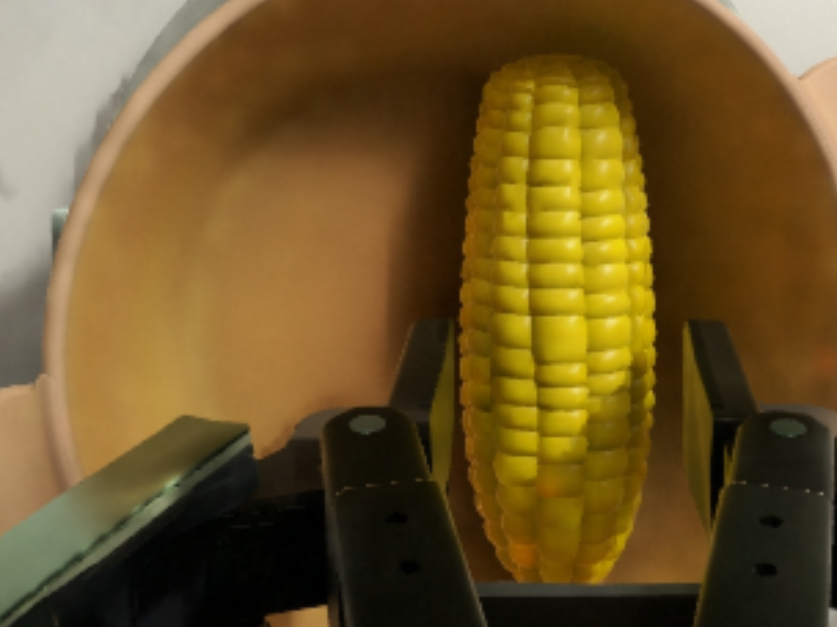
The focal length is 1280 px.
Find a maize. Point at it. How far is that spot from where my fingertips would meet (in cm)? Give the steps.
Where the fingertips would meet: pixel (570, 377), depth ≈ 20.6 cm
Maize: pixel (574, 193), depth ≈ 20.1 cm
Forward = object depth − fingertip depth = 20.1 − 20.6 = -0.5 cm
Right of the fingertips ≈ 0.0 cm
Down from the fingertips ≈ -3.0 cm
Straight-line distance = √(forward² + right² + down²) = √((-0.5)² + 0.0² + (-3.0)²) = 3.0 cm
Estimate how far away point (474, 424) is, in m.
0.21
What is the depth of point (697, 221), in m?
0.23
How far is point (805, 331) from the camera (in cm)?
21.0
